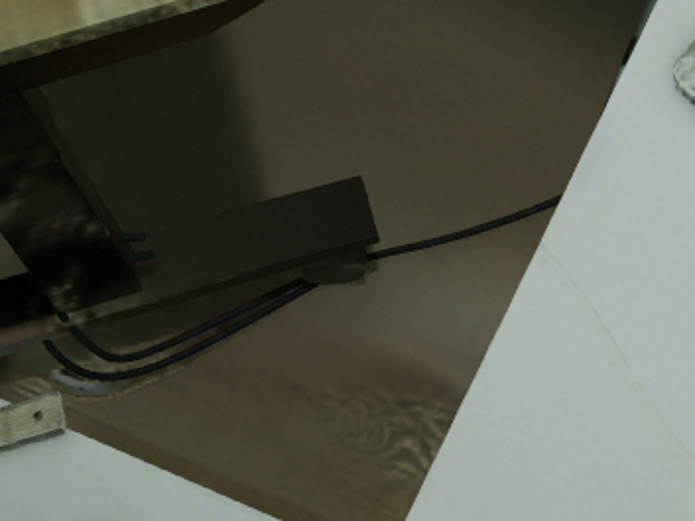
Q: Can you see whether the spot at (636,466) or the spot at (353,227) is farther from the camera?
A: The spot at (353,227).
Q: What distance is the spot at (449,341) from the camera at? Use m.
A: 2.71 m.
Q: What depth does the camera see the spot at (510,2) at? Use m.
A: 2.84 m.
Q: Range to the spot at (323,199)? Use m.
A: 2.66 m.
Q: Along the viewing direction, how far away is the spot at (495,297)? Use m.
A: 2.72 m.
Q: From the camera, how far is the spot at (314,280)? Use m.
A: 2.73 m.
Q: I'm wondering how far the spot at (636,466) is from the spot at (510,2). Use m.
A: 1.24 m.
